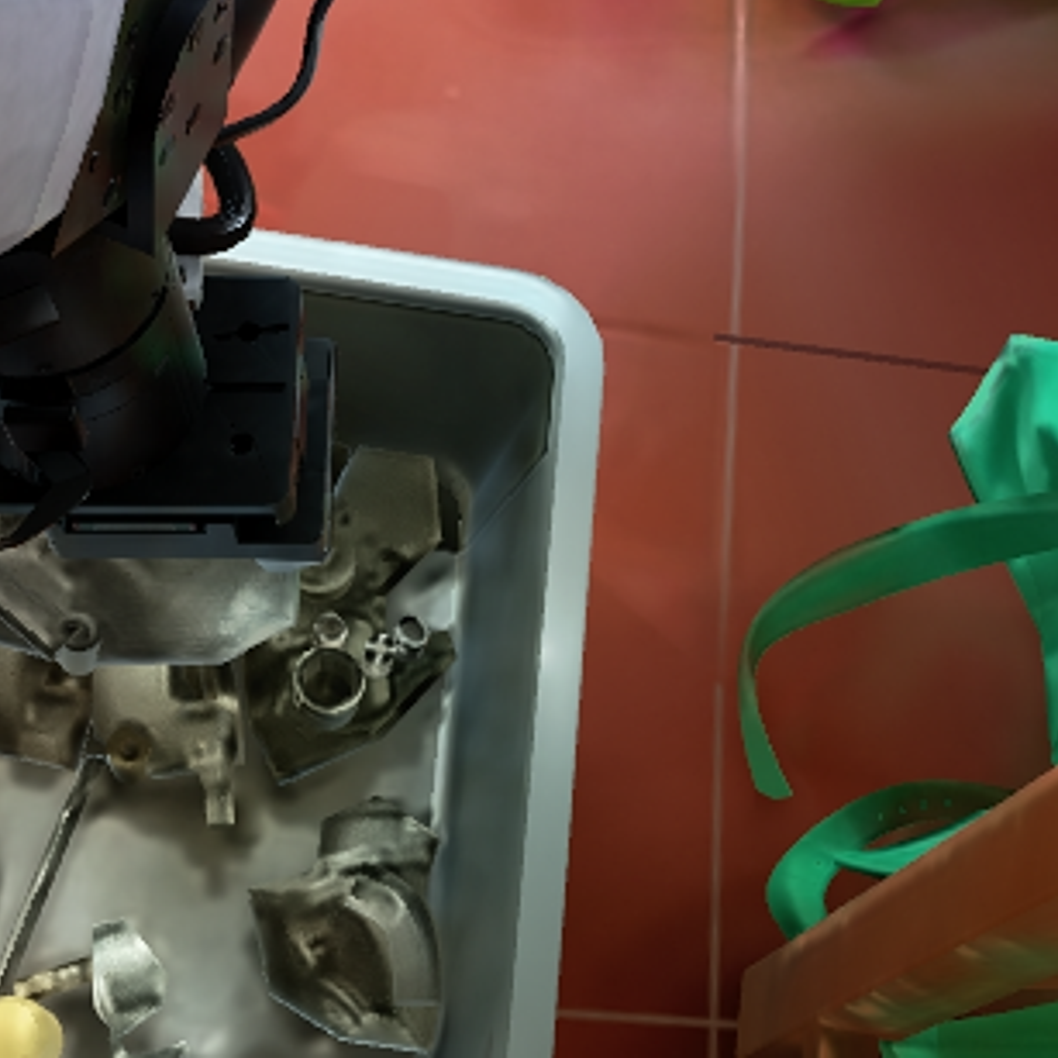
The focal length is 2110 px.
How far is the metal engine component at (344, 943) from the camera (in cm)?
77.1
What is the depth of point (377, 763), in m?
0.848
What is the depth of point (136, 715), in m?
0.783
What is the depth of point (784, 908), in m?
0.796
